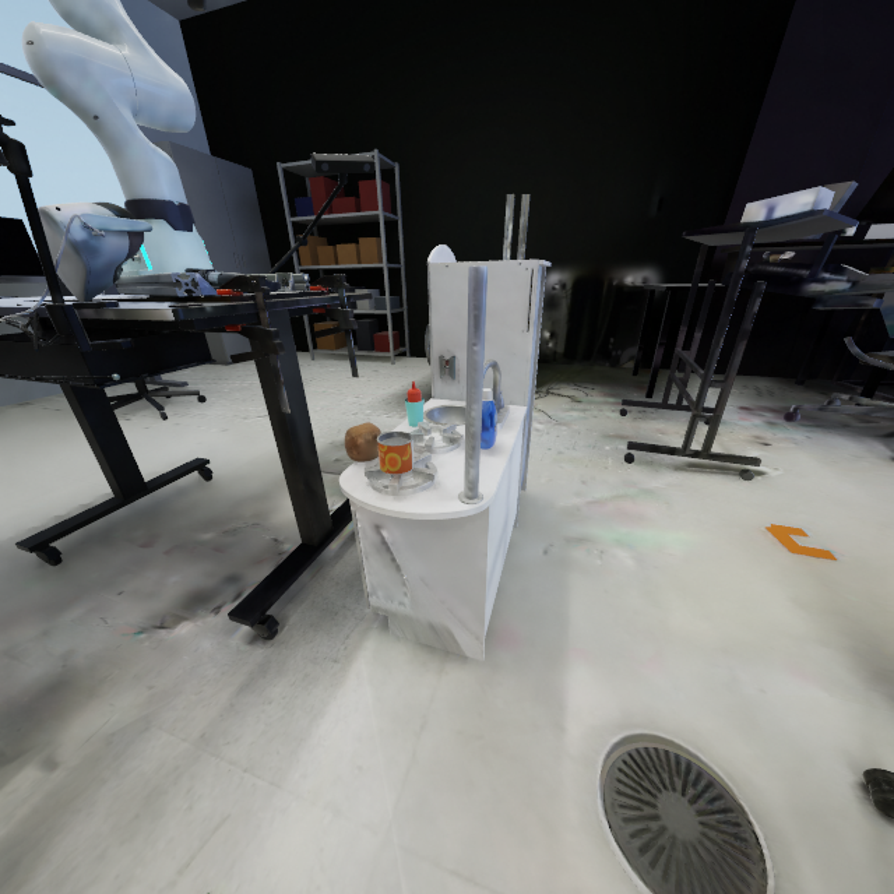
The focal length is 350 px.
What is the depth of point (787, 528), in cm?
121.6
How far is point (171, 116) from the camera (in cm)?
73.5
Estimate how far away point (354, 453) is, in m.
0.72
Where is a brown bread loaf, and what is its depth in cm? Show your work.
Position in the image: (366, 433)
Endpoints: (363, 423), (363, 462)
Size in the image = 462 − 423 = 39 px
Real size ≈ 8.0 cm
Distance = focal length × real size / size in the image = 350 × 8.0 / 39 = 71.8 cm
